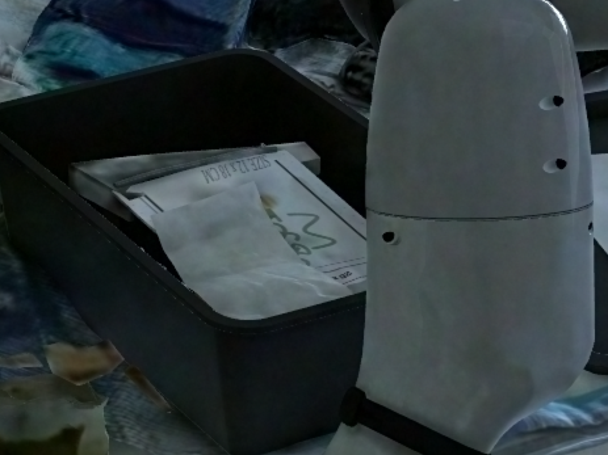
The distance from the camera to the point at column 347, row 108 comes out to 2.06 m.
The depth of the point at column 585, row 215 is 1.36 m.
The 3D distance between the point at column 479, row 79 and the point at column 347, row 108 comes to 0.73 m.
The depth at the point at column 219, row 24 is 2.33 m.
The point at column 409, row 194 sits 1.34 m from the camera.
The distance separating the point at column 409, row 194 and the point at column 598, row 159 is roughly 0.86 m.
